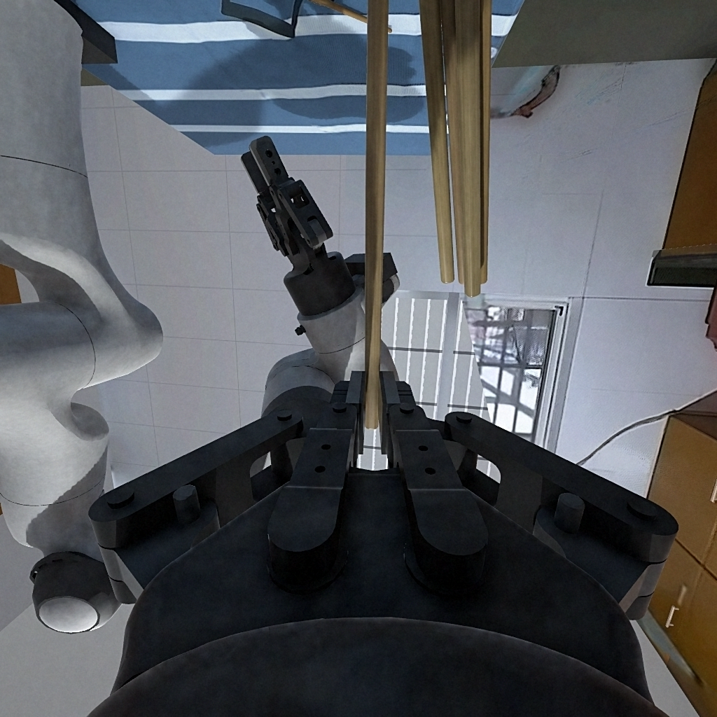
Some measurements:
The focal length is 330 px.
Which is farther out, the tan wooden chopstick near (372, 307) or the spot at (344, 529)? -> The tan wooden chopstick near (372, 307)
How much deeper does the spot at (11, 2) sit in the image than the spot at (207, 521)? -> 8.1 inches
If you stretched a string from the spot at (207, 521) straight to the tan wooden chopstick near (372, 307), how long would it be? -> 3.7 inches
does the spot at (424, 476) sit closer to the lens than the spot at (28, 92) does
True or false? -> True
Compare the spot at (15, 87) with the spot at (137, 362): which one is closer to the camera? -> The spot at (15, 87)
